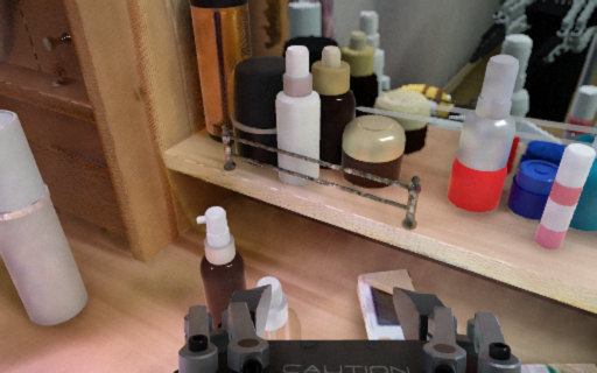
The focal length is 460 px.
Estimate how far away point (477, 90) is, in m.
0.342
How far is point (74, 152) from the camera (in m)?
0.450
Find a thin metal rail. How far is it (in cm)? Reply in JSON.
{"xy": [412, 198], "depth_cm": 31.4}
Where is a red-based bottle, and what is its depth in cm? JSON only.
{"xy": [487, 122], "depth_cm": 30.7}
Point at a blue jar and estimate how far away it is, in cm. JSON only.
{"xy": [519, 205], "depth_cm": 33.2}
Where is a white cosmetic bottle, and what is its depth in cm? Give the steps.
Position in the image: (304, 114)
Edges: (297, 97), (297, 153)
Apparent span = 153 - 97 = 56 px
Actual span ≈ 4.4 cm
Depth = focal length × actual span / apparent span = 460 × 4.4 / 56 = 36.1 cm
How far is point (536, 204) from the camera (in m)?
0.323
